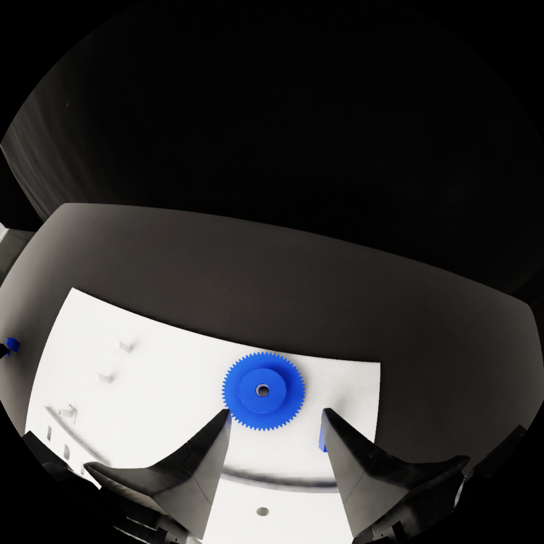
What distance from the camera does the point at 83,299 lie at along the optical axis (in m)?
0.185

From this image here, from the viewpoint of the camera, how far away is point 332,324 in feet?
0.598

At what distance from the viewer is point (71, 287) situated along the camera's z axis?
202 millimetres

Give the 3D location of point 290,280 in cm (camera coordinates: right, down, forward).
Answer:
(1.9, 0.8, 21.1)

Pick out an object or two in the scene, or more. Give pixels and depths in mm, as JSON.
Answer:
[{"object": "large blue gear", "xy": [270, 413], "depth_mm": 125}]

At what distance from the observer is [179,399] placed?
135mm

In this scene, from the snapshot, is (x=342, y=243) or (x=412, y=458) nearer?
(x=412, y=458)

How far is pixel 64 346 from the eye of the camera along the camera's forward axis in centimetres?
14.6

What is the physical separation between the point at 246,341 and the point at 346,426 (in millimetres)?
116

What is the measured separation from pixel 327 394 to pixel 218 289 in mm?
142

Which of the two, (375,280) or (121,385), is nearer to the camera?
(121,385)

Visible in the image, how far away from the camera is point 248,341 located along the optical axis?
0.174 metres

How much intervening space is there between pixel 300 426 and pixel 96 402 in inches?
7.54

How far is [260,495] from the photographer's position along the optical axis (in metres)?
0.082

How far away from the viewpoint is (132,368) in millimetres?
146

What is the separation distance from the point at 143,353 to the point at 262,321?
11.9cm

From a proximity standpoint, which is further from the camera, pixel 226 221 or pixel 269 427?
pixel 226 221

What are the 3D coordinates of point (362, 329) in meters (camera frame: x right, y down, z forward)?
(0.085, 0.055, 0.178)
